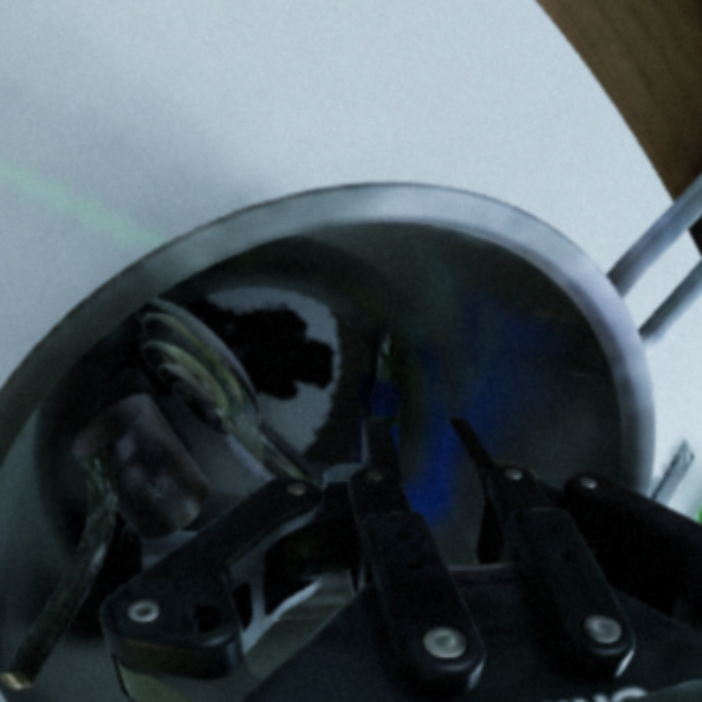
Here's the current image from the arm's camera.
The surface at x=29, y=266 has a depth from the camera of 14.7 cm.
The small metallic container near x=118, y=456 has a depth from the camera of 14.0 cm.
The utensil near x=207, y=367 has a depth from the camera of 17.2 cm.
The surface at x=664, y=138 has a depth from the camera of 134.9 cm.
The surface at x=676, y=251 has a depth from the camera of 28.9 cm.
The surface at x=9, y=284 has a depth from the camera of 14.5 cm.
